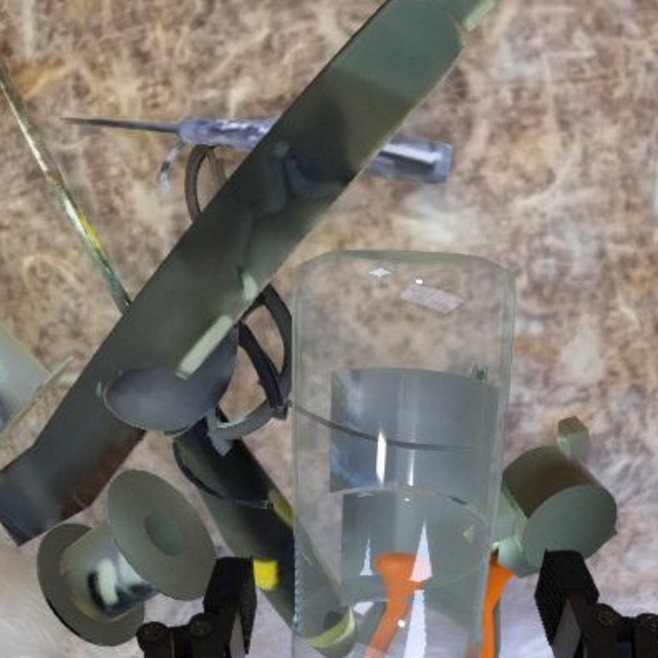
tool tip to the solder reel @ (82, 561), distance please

My estimate: 12.2 centimetres.

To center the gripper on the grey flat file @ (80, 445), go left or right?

My answer: left.

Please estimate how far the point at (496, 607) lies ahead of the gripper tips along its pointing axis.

Approx. 5.9 centimetres.

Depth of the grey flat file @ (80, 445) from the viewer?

Depth: 20.3 centimetres.

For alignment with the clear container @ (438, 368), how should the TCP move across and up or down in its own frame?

Go 0.9 centimetres right and 5.0 centimetres up.

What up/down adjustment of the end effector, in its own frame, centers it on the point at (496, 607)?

The up/down offset of the point at (496, 607) from the tool axis, in the tool frame, is 7.4 centimetres down.

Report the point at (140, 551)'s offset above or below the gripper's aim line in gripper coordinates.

It's 2.5 centimetres down in the gripper's frame.

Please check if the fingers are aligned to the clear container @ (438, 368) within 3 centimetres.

no

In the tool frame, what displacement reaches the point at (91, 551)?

Move 10.3 centimetres left, 3.3 centimetres down and 4.2 centimetres forward.

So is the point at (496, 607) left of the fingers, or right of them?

Hmm, right.

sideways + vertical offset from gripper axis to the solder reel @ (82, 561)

Move 10.8 centimetres left and 3.7 centimetres down.

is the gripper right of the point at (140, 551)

yes

